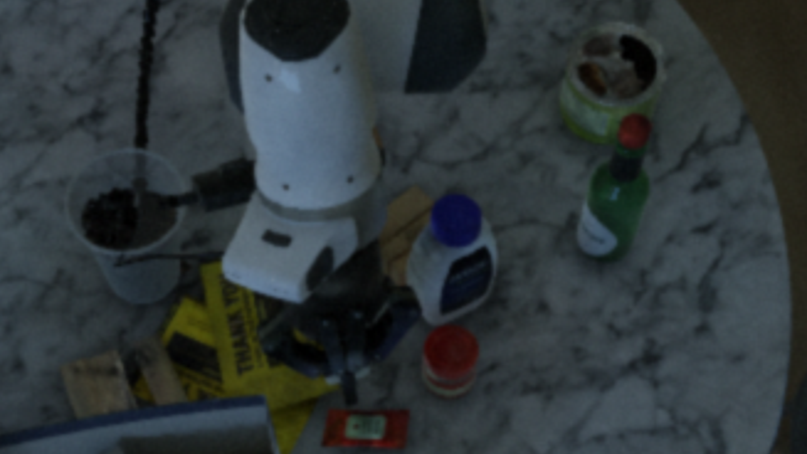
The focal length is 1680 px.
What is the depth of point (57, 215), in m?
1.47
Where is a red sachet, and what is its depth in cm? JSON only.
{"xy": [336, 428], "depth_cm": 137.8}
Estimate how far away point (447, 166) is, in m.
1.48
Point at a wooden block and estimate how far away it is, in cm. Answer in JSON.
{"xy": [151, 346], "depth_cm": 140.1}
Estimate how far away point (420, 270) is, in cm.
134.1
